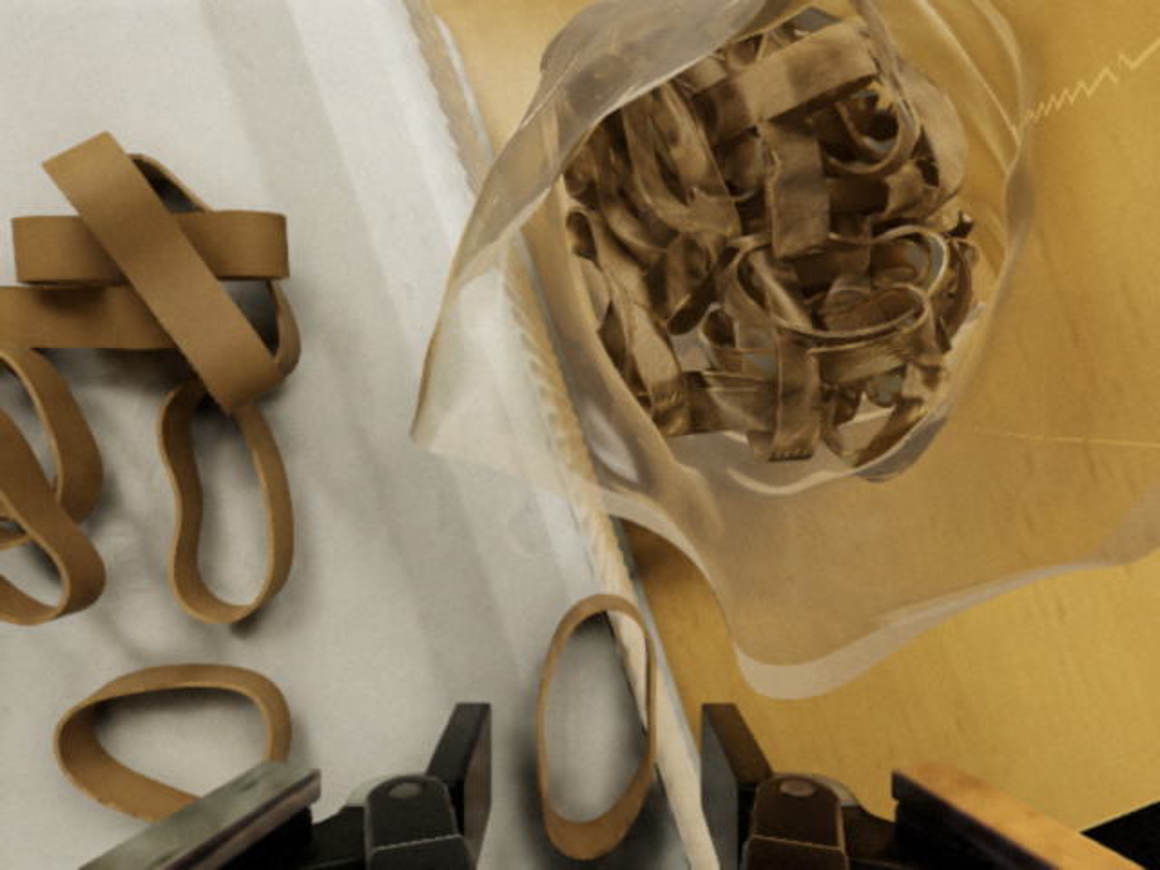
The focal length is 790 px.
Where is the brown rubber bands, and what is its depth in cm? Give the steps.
Location: (87, 486)
Edge pixels: (28, 348), (91, 512)
Size in the image = √((91 - 28)² + (512 - 348)²) = 176 px
True size ≈ 3.7 cm
Depth = focal length · true size / size in the image = 790 · 3.7 / 176 = 16.6 cm
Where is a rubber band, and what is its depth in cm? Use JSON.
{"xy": [182, 464], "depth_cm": 17.5}
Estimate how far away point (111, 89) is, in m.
0.181
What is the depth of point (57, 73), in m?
0.181
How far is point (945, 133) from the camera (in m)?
0.206
